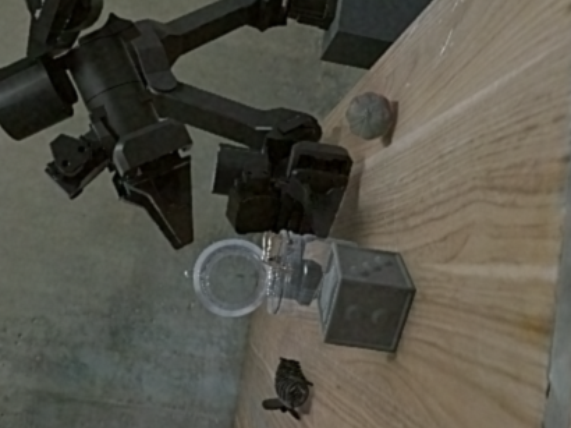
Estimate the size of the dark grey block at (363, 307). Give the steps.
Real span ≈ 7.5 cm
Endpoints: (357, 347), (374, 248)
Span in the image = sqrt((374 - 357)^2 + (347 - 248)^2) = 100 px
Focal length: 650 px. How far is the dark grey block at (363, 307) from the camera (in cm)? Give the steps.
Distance from the camera = focal length * real span / span in the image = 650 * 7.5 / 100 = 48.8 cm
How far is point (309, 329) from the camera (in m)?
0.795
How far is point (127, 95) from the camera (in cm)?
58.5
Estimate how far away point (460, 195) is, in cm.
40.0
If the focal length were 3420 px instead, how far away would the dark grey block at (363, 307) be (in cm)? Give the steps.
Distance from the camera = focal length * real span / span in the image = 3420 * 7.5 / 100 = 256.5 cm
